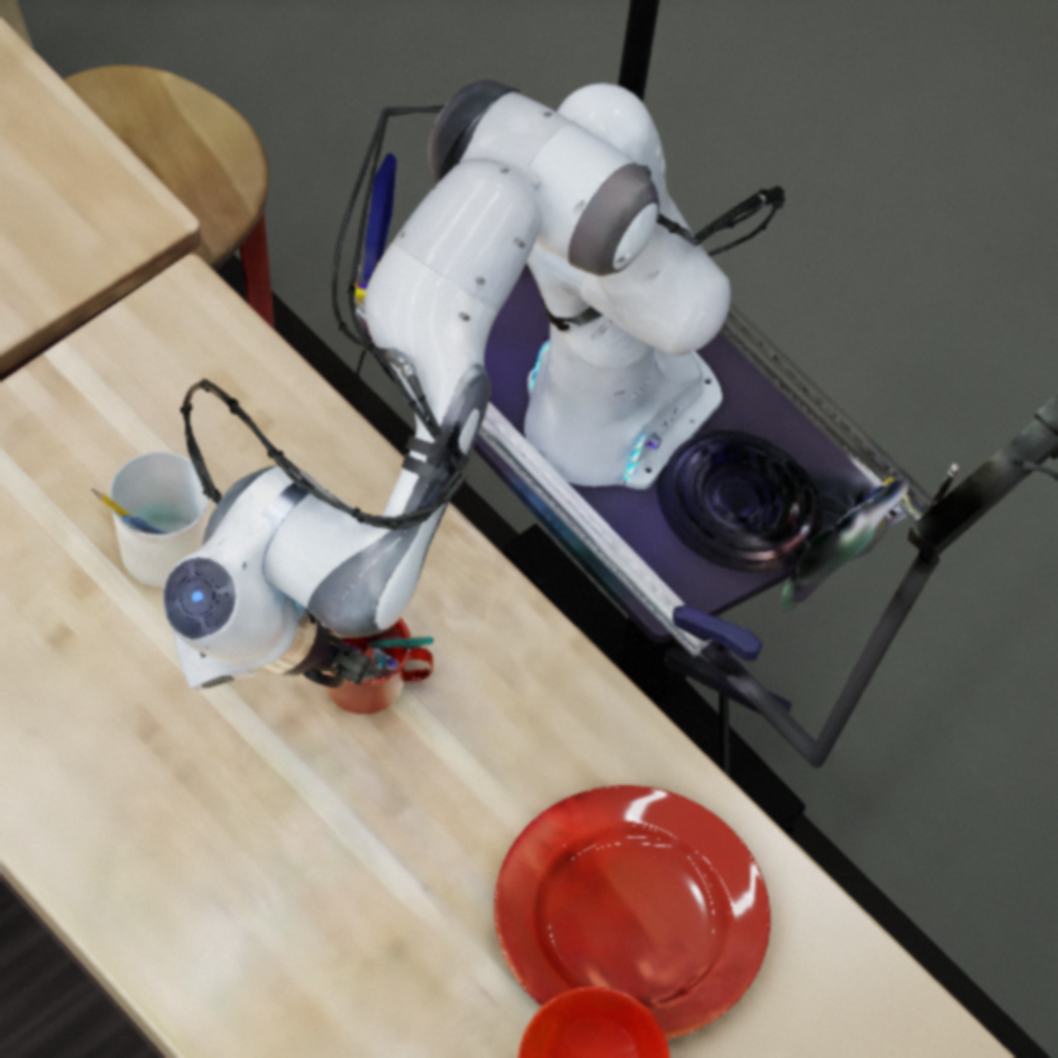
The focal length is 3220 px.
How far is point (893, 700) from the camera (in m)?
4.342
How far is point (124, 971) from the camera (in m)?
3.038
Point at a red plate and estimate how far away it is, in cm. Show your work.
Location: (627, 921)
Edges: (499, 870), (768, 941)
Span in the image = √((768 - 499)² + (941 - 870)²) = 278 px
Actual span ≈ 26.5 cm
Depth = focal length · actual span / span in the image = 3220 · 26.5 / 278 = 306.9 cm
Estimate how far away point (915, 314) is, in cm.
464.0
